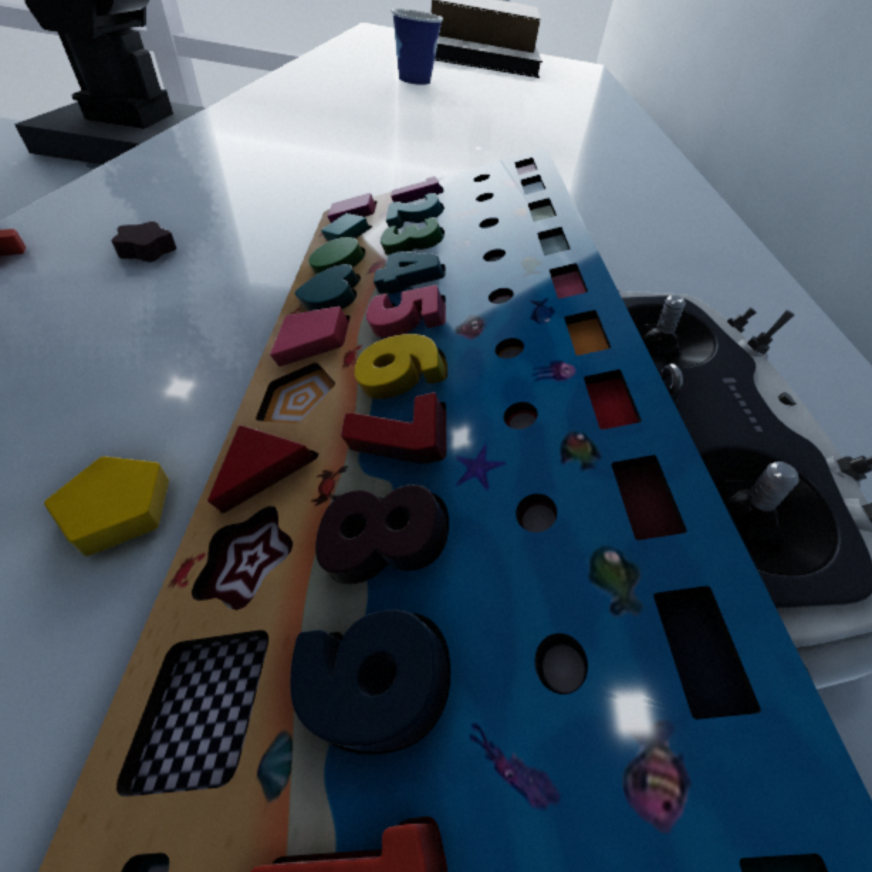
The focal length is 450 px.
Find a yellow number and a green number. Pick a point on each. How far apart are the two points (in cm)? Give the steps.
Yellow number: at (416, 355), depth ≈ 18.6 cm
Green number: at (405, 237), depth ≈ 26.5 cm
Gap across the image ≈ 7.5 cm
Depth gap = 26.5 - 18.6 = 7.9 cm
Distance = √(gap across the image² + depth gap²) = √(7.5² + 7.9²) = 10.9 cm
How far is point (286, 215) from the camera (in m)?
0.356
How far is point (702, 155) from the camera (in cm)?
66.4
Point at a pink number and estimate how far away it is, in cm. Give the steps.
Pixel: (405, 318)
Edges: (366, 319), (444, 304)
Size in pixels = √((444 - 366)² + (319 - 304)²) = 79 px
Actual size ≈ 3.8 cm
Distance from the camera = focal length × actual size / size in pixels = 450 × 3.8 / 79 = 21.6 cm
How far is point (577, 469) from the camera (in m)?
0.139
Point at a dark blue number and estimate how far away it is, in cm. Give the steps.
Pixel: (345, 682)
Edges: (292, 706), (447, 663)
Size in pixels = √((447 - 292)² + (706 - 663)²) = 161 px
Actual size ≈ 3.7 cm
Distance from the camera = focal length × actual size / size in pixels = 450 × 3.7 / 161 = 10.3 cm
